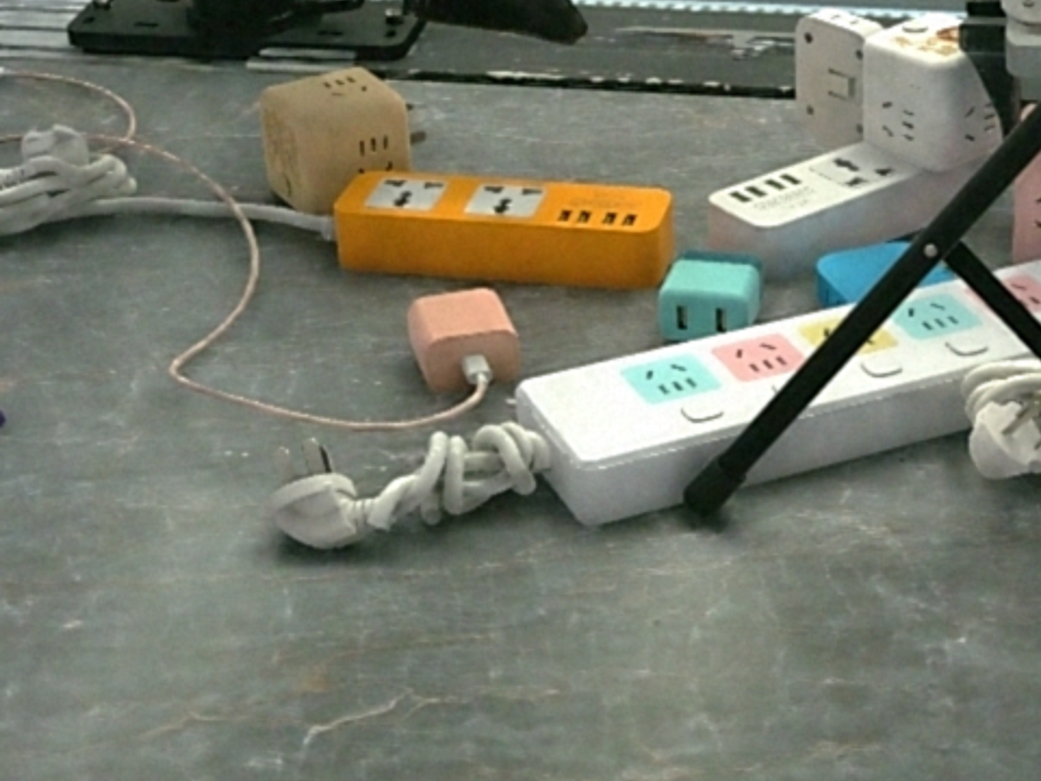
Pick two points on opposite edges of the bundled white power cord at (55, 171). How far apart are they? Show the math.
Physical span: about 3.9 cm
Endpoints: (43, 132), (67, 205)
Span in pixels = sqrt((67 - 43)^2 + (205 - 132)^2) = 77 px
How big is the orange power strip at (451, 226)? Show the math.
Physical span: about 17.5 cm
Endpoints: (323, 218), (674, 240)
Span in pixels = sqrt((674 - 323)^2 + (240 - 218)^2) = 352 px
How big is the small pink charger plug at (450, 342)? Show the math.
Physical span: about 4.5 cm
Endpoints: (414, 348), (515, 333)
Span in pixels = sqrt((515 - 414)^2 + (348 - 333)^2) = 102 px
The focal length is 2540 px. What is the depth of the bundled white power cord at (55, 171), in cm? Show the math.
Depth = focal length * physical span / span in pixels = 2540 * 3.9 / 77 = 128.6 cm
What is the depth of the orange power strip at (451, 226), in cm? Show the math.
Depth = focal length * physical span / span in pixels = 2540 * 17.5 / 352 = 126.3 cm
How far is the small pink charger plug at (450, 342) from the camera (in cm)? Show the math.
Depth = focal length * physical span / span in pixels = 2540 * 4.5 / 102 = 112.1 cm
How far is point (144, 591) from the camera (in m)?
0.981
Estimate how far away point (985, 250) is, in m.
1.244
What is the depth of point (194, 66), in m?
1.455
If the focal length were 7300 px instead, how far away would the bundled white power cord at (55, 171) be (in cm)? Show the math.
Depth = focal length * physical span / span in pixels = 7300 * 3.9 / 77 = 369.7 cm
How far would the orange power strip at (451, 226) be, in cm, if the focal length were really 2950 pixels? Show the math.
Depth = focal length * physical span / span in pixels = 2950 * 17.5 / 352 = 146.7 cm
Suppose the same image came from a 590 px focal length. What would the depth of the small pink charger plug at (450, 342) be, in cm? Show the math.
Depth = focal length * physical span / span in pixels = 590 * 4.5 / 102 = 26.0 cm
